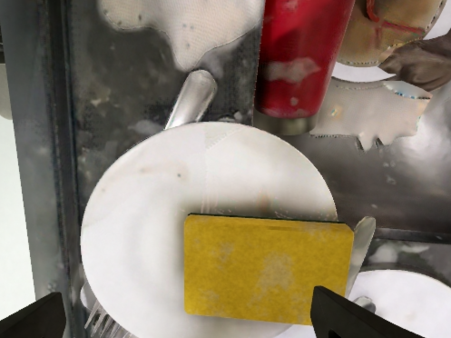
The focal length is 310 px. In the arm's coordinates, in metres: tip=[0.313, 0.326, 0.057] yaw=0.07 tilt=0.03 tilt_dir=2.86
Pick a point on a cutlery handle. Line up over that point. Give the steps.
Cutlery handle: at (196, 91)
Spot straight below the gripper: (195, 190)
Gap right in the picture: about 0.001 m
Gap up in the picture: about 0.067 m
Picture right, in the arm's axes = (cos(yaw), sin(yaw)) = (cos(0.07), sin(0.07)) = (0.998, 0.070)
Picture up, in the arm's axes = (-sin(yaw), cos(yaw)) = (-0.070, 0.998)
Move = gap right * picture right + gap up * picture up = 0.001 * (0.998, 0.070) + 0.067 * (-0.070, 0.998) = (-0.004, 0.067) m
Target = tip + move = (0.313, 0.326) + (-0.004, 0.067) = (0.309, 0.393) m
Length of the move = sqrt((-0.004)^2 + 0.067^2) = 0.067 m
Lined up already (within 0.02 m)? 0.067 >= 0.02, so no
